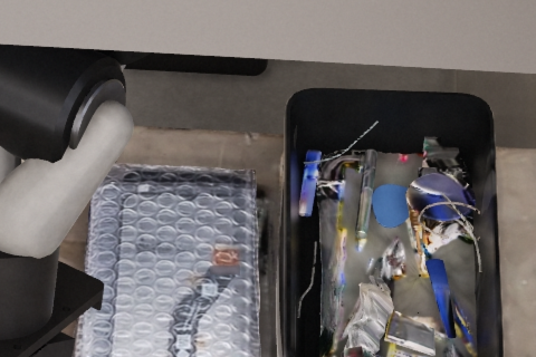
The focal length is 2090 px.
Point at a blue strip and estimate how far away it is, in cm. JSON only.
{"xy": [432, 267], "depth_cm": 112.1}
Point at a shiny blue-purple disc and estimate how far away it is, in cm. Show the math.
Position in the image: (415, 193)
Edge pixels: (406, 196), (471, 187)
Size in pixels = √((471 − 406)² + (196 − 187)²) = 66 px
Physical size ≈ 3.6 cm
Distance = focal length × physical size ÷ size in pixels = 2090 × 3.6 ÷ 66 = 114.0 cm
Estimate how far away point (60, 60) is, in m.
0.92
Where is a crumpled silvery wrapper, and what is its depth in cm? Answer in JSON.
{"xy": [362, 348], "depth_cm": 107.8}
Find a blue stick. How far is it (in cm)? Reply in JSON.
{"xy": [312, 167], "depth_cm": 116.6}
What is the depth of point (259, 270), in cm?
114.0
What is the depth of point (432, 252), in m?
1.13
